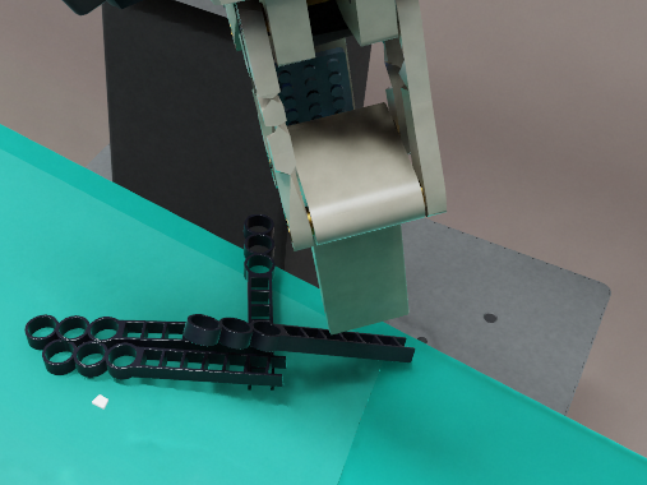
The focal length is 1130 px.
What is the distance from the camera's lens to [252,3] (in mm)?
194

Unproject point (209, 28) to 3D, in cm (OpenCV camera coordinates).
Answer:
(-5.9, -11.1, 58.8)

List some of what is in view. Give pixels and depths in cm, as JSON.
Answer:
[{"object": "black plastic strip", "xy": [341, 345], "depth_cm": 32.1}]

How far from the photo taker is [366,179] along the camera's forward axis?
0.727 ft

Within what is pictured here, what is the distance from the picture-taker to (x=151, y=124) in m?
0.65

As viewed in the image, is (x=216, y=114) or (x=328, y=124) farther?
(x=216, y=114)

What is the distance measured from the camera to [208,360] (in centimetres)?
32.0

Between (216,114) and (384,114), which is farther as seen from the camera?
(216,114)

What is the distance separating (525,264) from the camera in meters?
1.03

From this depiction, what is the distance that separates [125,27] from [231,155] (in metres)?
0.09

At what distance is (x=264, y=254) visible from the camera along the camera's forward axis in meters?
0.35

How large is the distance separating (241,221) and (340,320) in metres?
0.40

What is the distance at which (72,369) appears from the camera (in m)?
0.32

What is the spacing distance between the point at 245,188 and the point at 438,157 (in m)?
0.44

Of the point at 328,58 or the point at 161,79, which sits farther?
the point at 161,79

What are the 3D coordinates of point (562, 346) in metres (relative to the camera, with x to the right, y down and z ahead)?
(0.203, 0.089, 0.960)

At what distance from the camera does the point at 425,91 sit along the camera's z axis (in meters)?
0.21

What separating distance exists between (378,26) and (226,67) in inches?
16.16
